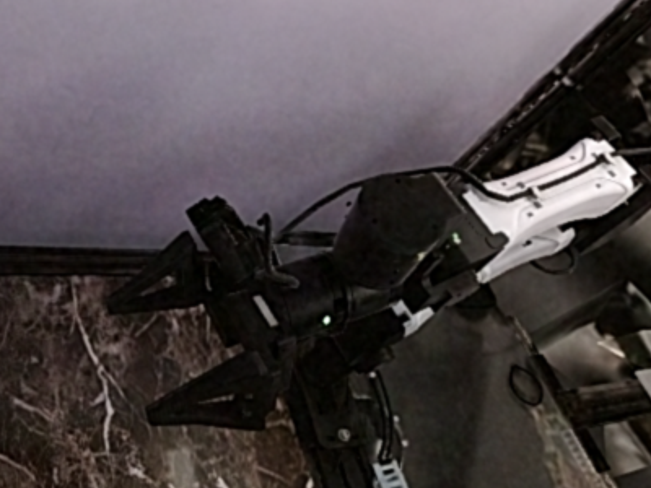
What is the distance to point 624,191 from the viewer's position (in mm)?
559

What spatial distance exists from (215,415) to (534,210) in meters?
0.311

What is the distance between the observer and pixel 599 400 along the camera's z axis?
3.348 feet

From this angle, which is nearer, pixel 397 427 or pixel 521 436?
pixel 397 427

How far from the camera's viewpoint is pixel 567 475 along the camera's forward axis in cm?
88.2

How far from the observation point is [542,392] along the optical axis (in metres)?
0.961

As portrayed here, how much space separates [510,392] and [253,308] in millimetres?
663

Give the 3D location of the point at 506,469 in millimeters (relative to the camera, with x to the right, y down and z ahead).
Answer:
(236, 305, 820)

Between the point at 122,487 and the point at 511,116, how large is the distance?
2.120ft

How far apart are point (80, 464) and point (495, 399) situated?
2.016 feet

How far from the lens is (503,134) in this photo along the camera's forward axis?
804 millimetres

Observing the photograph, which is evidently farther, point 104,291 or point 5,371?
point 104,291

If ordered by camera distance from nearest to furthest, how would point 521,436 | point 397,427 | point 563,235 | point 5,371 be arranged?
point 5,371 < point 563,235 < point 397,427 < point 521,436

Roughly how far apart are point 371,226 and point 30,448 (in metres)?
0.380

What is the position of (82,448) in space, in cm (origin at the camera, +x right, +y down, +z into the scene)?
(-23.3, 19.6, 51.3)

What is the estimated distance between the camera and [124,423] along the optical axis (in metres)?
0.550

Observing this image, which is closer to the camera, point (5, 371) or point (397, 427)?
point (5, 371)

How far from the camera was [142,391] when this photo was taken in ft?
1.910

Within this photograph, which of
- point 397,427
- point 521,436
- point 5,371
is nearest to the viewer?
point 5,371

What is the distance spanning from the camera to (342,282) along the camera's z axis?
1.362 ft

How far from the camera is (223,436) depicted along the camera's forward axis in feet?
1.990

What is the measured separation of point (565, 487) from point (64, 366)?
2.318ft

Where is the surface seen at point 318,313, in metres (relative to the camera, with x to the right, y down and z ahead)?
(-0.008, 0.049, 0.406)
